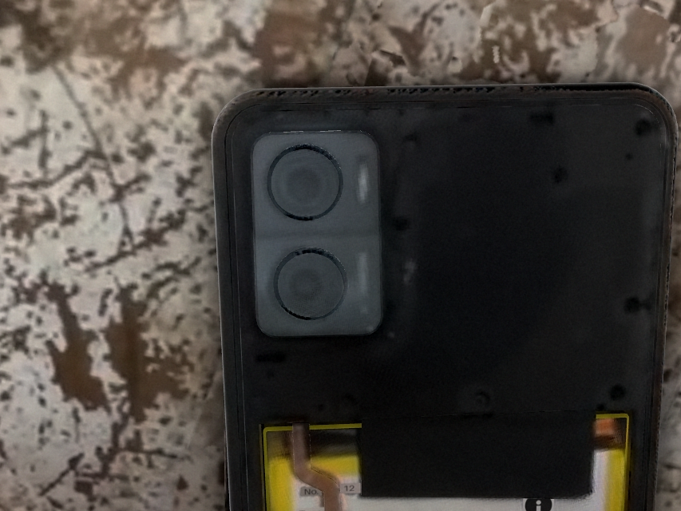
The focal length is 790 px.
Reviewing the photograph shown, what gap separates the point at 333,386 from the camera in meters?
0.13

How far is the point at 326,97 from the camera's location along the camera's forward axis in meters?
0.12

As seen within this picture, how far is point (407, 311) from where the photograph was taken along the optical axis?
123mm

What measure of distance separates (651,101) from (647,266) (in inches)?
0.99

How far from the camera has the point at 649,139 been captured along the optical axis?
0.390ft

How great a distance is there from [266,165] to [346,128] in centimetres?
1.3

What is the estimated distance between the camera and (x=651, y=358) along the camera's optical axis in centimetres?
12.6

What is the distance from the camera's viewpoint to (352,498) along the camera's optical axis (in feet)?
0.42

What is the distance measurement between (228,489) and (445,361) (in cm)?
4.4

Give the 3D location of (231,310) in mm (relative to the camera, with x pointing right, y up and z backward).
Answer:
(-17, -9, -123)

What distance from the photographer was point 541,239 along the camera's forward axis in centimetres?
12.1

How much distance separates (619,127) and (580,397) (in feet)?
0.14

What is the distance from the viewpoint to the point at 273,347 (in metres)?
0.12

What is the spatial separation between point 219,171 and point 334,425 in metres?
0.04

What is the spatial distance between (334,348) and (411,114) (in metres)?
0.04

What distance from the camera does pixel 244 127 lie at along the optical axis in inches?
4.63

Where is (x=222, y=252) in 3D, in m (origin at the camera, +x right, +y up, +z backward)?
(-0.018, 0.000, -0.121)

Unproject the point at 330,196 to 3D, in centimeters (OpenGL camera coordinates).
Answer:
(-0.1, 0.9, -11.8)
